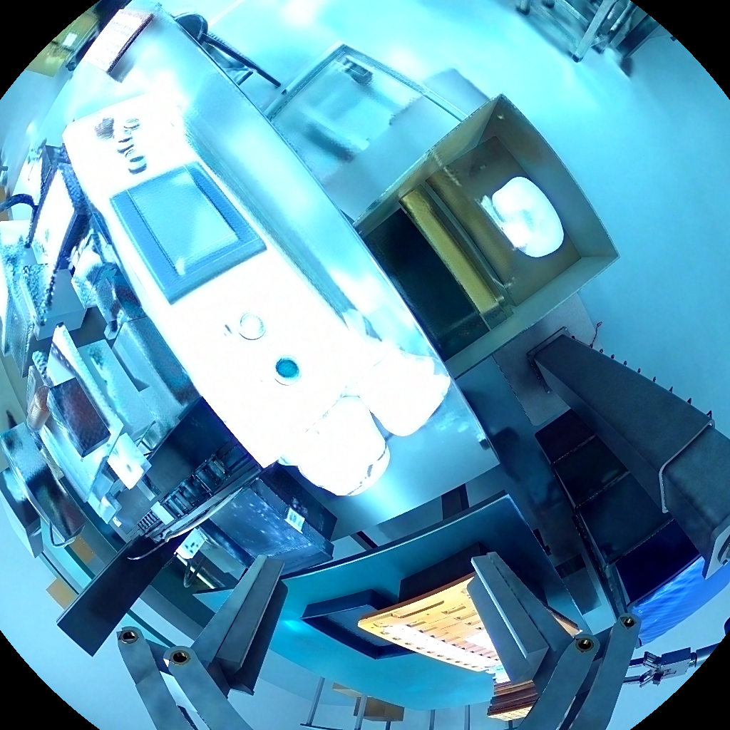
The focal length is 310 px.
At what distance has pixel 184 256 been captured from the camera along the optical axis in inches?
13.17

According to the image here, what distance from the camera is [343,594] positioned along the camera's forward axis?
0.464m

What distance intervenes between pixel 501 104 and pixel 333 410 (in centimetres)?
74.7

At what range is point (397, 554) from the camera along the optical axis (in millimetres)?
408

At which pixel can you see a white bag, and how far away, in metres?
(517, 207), 0.636 metres

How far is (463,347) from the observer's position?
753 millimetres

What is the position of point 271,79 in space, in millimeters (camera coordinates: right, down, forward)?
(-381, -1169, 851)

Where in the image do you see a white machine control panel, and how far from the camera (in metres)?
[161, 232], 0.323 metres

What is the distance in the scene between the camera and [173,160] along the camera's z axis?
347 millimetres

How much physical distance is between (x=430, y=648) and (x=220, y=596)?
1.750ft

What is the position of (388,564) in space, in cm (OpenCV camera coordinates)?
(3.6, 31.2, 41.8)

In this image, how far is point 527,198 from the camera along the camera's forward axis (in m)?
0.627

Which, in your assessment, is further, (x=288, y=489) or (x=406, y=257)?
(x=406, y=257)

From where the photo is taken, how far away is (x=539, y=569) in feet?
1.260

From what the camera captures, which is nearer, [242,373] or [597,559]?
[242,373]

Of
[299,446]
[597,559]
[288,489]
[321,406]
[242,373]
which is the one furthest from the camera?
[597,559]

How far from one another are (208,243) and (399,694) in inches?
57.29

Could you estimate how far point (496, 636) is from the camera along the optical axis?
7.6 cm

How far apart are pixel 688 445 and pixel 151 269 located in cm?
87.7

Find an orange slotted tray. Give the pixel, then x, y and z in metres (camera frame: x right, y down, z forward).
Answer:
[443,614], at (0.101, 0.320, 0.299)
